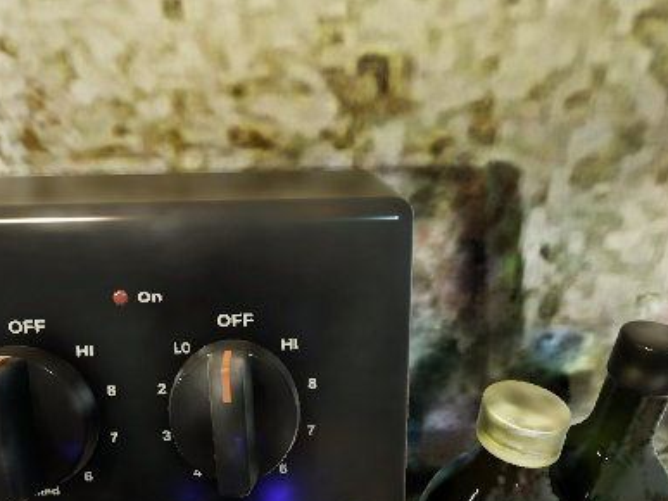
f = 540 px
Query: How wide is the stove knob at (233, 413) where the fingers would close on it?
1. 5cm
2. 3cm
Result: 1
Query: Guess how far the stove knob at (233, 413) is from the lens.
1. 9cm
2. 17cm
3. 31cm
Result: 2
